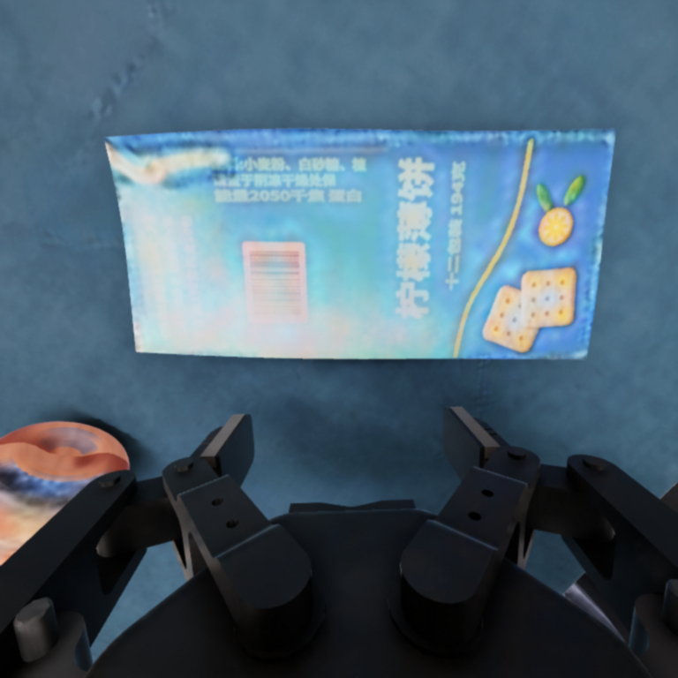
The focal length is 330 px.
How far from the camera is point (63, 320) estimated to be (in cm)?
18.6

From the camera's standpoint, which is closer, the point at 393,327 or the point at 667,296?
the point at 393,327

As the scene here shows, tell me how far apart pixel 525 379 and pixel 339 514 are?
16.4 centimetres

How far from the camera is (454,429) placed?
5.05 inches

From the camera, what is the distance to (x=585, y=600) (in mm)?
378

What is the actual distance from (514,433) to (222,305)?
0.608 feet

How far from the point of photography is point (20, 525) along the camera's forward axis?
0.140 meters

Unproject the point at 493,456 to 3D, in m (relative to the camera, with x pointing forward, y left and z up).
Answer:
(0.097, -0.046, -0.035)

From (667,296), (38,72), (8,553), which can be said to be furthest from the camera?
(667,296)

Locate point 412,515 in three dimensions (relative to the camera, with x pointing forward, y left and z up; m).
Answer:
(0.076, -0.017, -0.041)

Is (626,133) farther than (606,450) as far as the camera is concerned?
No

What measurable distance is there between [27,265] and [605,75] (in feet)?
1.053

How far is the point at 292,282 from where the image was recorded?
149 millimetres

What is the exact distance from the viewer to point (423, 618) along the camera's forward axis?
4.8 cm

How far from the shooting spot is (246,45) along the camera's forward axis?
0.162m

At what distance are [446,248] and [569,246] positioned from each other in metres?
0.055

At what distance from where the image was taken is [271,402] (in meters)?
0.197
